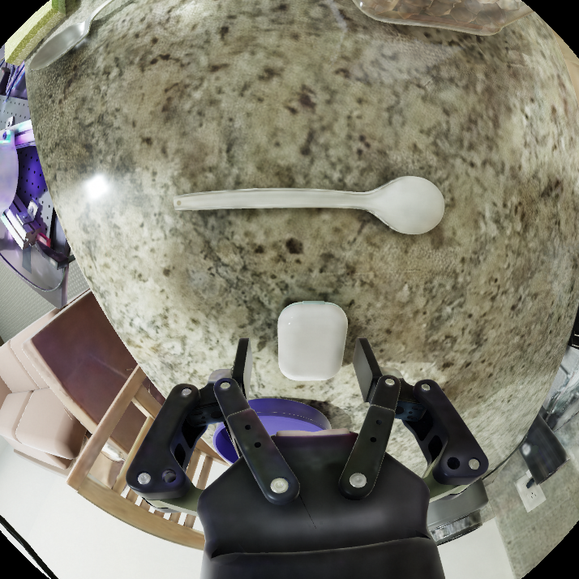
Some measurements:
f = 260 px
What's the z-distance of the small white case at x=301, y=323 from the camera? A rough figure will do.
Roughly 15 cm.
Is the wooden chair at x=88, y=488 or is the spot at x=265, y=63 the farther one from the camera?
That's the wooden chair at x=88, y=488.
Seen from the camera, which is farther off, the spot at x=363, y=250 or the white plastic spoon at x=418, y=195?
The spot at x=363, y=250 is further away.
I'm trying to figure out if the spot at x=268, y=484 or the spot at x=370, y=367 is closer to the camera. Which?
It looks like the spot at x=268, y=484 is nearer.
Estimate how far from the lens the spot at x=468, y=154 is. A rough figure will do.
13 cm or so.
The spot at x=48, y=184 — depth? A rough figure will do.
Approximately 13 cm.
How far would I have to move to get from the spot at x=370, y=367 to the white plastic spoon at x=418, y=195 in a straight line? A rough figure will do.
roughly 10 cm
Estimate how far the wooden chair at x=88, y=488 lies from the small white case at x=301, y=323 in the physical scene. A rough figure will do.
The distance is about 63 cm.
